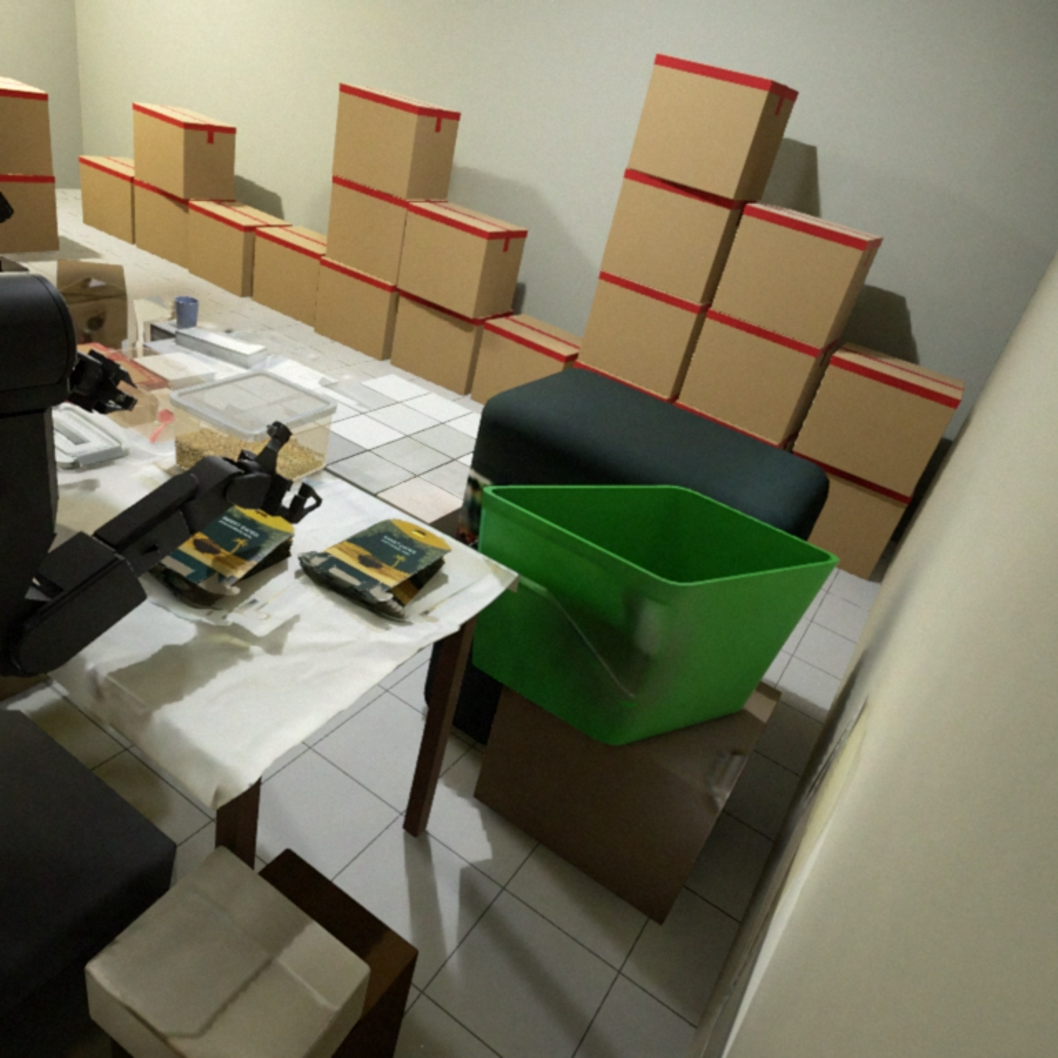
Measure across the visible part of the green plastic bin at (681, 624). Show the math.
Real size ~ 55.1 cm
Opposite edges: (648, 736), (662, 486)
Size in the image = sqrt((662 - 648)**2 + (736 - 486)**2) = 250 px
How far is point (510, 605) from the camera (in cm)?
164.2
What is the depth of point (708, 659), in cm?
162.5
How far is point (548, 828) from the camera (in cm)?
188.4
